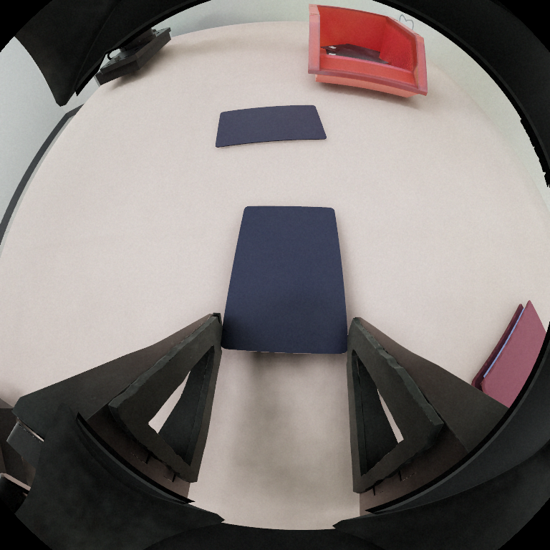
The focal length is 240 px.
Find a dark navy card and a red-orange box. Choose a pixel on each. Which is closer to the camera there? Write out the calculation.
Dark navy card: at (271, 284), depth ≈ 11.3 cm
Red-orange box: at (402, 63), depth ≈ 18.1 cm
Depths: 11.3 < 18.1
Closer: dark navy card
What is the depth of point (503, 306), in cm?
11.4
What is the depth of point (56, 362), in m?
0.113
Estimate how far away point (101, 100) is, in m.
0.241
